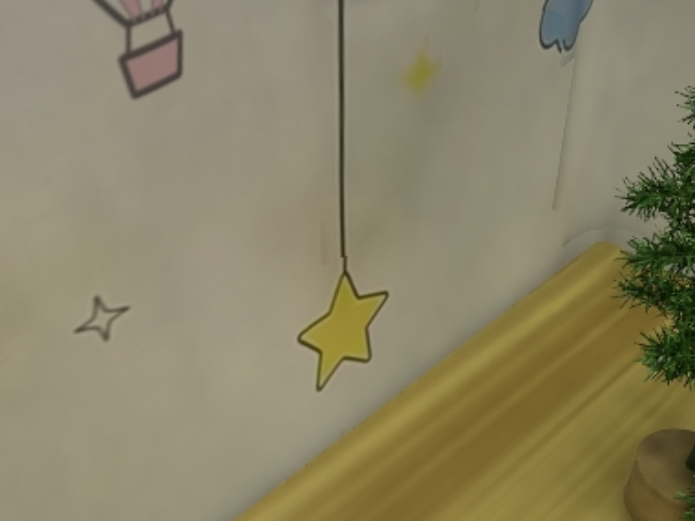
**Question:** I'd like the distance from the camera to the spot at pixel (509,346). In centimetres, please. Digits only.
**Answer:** 76.2

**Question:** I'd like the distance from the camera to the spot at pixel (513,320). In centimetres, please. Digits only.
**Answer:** 79.1

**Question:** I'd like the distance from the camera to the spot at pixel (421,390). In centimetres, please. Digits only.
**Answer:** 71.5

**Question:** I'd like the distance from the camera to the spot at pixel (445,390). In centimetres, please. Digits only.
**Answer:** 71.6

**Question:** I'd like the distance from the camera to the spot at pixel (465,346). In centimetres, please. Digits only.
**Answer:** 76.1

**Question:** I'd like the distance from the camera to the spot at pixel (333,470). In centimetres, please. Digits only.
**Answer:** 64.4

